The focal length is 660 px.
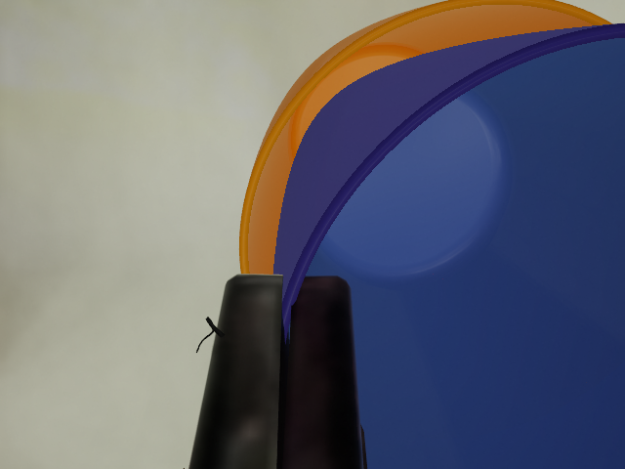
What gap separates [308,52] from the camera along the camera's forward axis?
0.17 metres

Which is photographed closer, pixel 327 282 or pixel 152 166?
pixel 327 282

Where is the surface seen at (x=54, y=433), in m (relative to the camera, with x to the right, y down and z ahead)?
(-0.080, 0.061, 0.204)

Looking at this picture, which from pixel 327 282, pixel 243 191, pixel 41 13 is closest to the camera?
pixel 327 282

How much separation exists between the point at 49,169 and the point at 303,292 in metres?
0.13

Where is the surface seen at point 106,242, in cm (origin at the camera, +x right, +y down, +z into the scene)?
(-5.7, 0.2, 18.5)

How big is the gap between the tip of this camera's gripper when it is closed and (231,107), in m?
0.11

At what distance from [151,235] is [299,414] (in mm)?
137

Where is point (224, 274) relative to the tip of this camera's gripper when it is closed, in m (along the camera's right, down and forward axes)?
(-0.023, -0.001, 0.111)

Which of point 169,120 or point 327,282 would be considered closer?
point 327,282

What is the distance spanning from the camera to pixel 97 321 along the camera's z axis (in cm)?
19.3

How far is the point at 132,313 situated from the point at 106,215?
3.1 centimetres

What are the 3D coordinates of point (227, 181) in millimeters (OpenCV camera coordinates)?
(-24, -15, 183)

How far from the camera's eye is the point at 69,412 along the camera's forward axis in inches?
7.96

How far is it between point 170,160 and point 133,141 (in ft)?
0.04

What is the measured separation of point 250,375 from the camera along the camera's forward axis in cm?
6.1

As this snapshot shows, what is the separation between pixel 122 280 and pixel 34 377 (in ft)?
0.14

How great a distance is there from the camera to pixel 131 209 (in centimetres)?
18.2

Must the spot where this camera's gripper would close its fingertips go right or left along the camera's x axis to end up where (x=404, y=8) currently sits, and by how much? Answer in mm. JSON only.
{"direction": "right", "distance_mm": 27}

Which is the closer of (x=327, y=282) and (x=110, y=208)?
(x=327, y=282)

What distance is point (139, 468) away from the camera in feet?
0.70

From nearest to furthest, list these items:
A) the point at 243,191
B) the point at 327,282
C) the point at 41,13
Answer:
the point at 327,282 < the point at 41,13 < the point at 243,191

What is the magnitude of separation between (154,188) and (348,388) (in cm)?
13.2

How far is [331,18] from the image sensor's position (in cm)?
17.1

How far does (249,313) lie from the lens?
6.9cm

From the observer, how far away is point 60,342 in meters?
0.19

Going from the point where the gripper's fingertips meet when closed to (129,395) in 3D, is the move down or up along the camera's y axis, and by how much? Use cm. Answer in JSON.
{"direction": "down", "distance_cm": 3.7}
